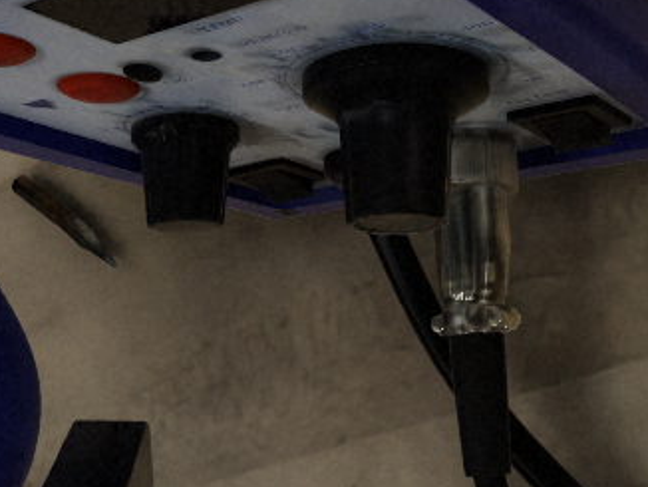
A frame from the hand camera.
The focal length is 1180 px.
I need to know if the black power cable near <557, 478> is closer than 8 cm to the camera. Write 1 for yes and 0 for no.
0
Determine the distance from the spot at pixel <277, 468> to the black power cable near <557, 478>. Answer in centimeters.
distance from the spot at pixel <277, 468> to the black power cable near <557, 478> is roughly 7.2 cm
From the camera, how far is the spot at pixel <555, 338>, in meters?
Seen from the camera, the spot at pixel <555, 338> lies at a depth of 0.219 m.
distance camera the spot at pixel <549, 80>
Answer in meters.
The range from the camera to the spot at pixel <549, 80> is 0.174 m.
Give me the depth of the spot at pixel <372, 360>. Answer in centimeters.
The spot at pixel <372, 360> lies at roughly 24.1 cm from the camera.
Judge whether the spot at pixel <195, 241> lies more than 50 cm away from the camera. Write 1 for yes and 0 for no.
0
